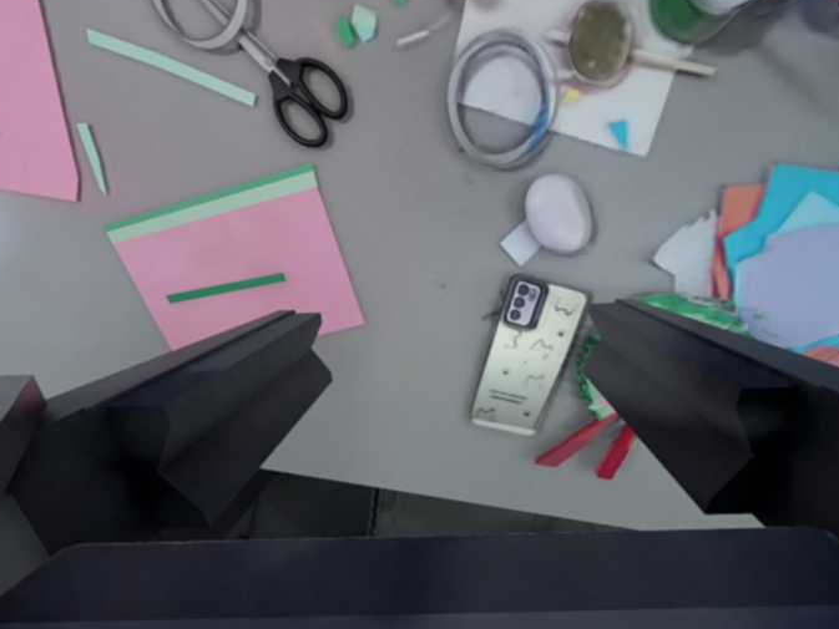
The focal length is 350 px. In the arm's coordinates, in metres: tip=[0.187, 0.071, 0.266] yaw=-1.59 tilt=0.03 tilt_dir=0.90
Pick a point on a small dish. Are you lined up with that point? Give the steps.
Small dish: at (596, 31)
Going straight down, the gripper lands at: (464, 269)
Error right in the image ~ 0.101 m
Error up in the image ~ 0.169 m
Image right, in the arm's axes = (cos(yaw), sin(yaw)) = (cos(-1.59), sin(-1.59)) = (-0.019, -1.000)
Image up, in the arm's axes = (-sin(yaw), cos(yaw)) = (1.000, -0.019)
Move = error right * image right + error up * image up = 0.101 * (-0.019, -1.000) + 0.169 * (1.000, -0.019) = (0.167, -0.104) m
Goal = tip + move = (0.187, 0.071) + (0.167, -0.104) = (0.354, -0.033) m
Distance to move = sqrt(0.167**2 + (-0.104)**2) = 0.197 m
Lined up (within 0.02 m)? 0.197 >= 0.02, so no
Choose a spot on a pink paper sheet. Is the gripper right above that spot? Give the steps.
Pink paper sheet: at (181, 252)
Going straight down, the gripper lands at: (464, 269)
Error right in the image ~ -0.272 m
Error up in the image ~ 0.024 m
Image right, in the arm's axes = (cos(yaw), sin(yaw)) = (cos(-1.59), sin(-1.59)) = (-0.019, -1.000)
Image up, in the arm's axes = (-sin(yaw), cos(yaw)) = (1.000, -0.019)
Move = error right * image right + error up * image up = -0.272 * (-0.019, -1.000) + 0.024 * (1.000, -0.019) = (0.029, 0.272) m
Goal = tip + move = (0.187, 0.071) + (0.029, 0.272) = (0.216, 0.343) m
Distance to move = sqrt(0.029**2 + 0.272**2) = 0.274 m
Lined up (within 0.02 m)? 0.274 >= 0.02, so no
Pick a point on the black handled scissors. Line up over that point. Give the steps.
Black handled scissors: at (284, 75)
Going straight down, the gripper lands at: (464, 269)
Error right in the image ~ -0.141 m
Error up in the image ~ 0.156 m
Image right, in the arm's axes = (cos(yaw), sin(yaw)) = (cos(-1.59), sin(-1.59)) = (-0.019, -1.000)
Image up, in the arm's axes = (-sin(yaw), cos(yaw)) = (1.000, -0.019)
Move = error right * image right + error up * image up = -0.141 * (-0.019, -1.000) + 0.156 * (1.000, -0.019) = (0.159, 0.138) m
Goal = tip + move = (0.187, 0.071) + (0.159, 0.138) = (0.346, 0.209) m
Distance to move = sqrt(0.159**2 + 0.138**2) = 0.211 m
Lined up already (within 0.02 m)? 0.211 >= 0.02, so no
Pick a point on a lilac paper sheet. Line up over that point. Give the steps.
Lilac paper sheet: at (824, 292)
Going straight down, the gripper lands at: (464, 269)
Error right in the image ~ 0.330 m
Error up in the image ~ -0.028 m
Image right, in the arm's axes = (cos(yaw), sin(yaw)) = (cos(-1.59), sin(-1.59)) = (-0.019, -1.000)
Image up, in the arm's axes = (-sin(yaw), cos(yaw)) = (1.000, -0.019)
Move = error right * image right + error up * image up = 0.330 * (-0.019, -1.000) + (-0.028) * (1.000, -0.019) = (-0.034, -0.329) m
Goal = tip + move = (0.187, 0.071) + (-0.034, -0.329) = (0.153, -0.258) m
Distance to move = sqrt((-0.034)**2 + (-0.329)**2) = 0.331 m
Lined up already (within 0.02 m)? 0.331 >= 0.02, so no
